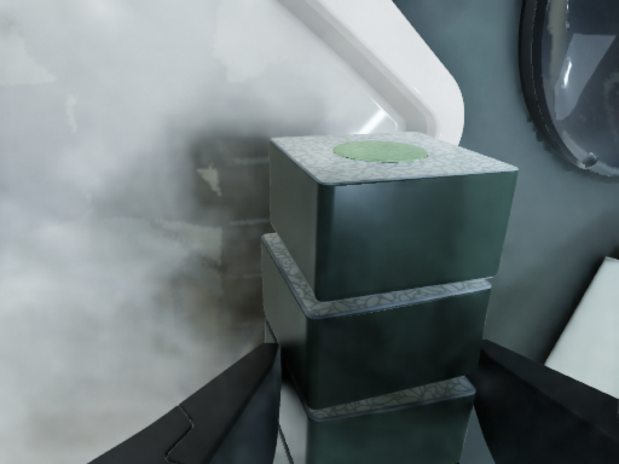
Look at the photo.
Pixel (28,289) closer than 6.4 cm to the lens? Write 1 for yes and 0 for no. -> 0
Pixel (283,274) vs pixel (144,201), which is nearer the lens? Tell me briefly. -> Of the two, pixel (283,274) and pixel (144,201), the one nearest the camera is pixel (283,274).
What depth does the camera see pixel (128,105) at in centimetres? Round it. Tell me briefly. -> Measured from the camera, pixel (128,105) is 12 cm away.
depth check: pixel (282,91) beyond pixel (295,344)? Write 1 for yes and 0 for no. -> 1
